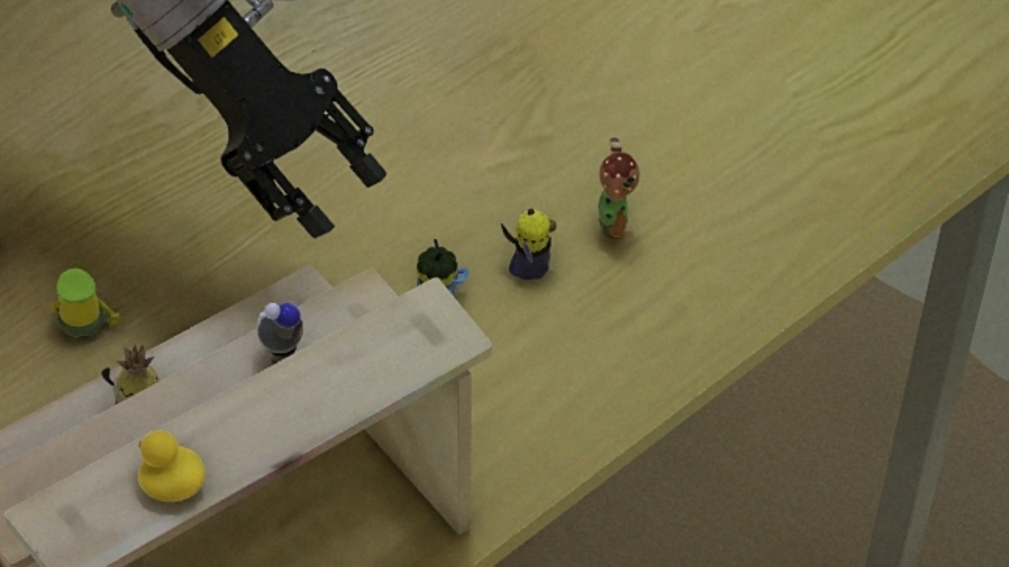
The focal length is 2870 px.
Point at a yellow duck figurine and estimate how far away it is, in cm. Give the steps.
Pixel: (185, 477)
Edge pixels: (171, 435), (171, 501)
Size in the image = 501 - 435 = 66 px
Actual size ~ 3.6 cm
Distance from the camera = focal length * actual size / size in the image = 2870 * 3.6 / 66 = 156.5 cm
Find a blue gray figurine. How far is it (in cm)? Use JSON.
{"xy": [270, 327], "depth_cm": 170.3}
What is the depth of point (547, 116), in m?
2.02
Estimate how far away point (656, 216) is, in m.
1.96
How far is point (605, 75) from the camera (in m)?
2.05
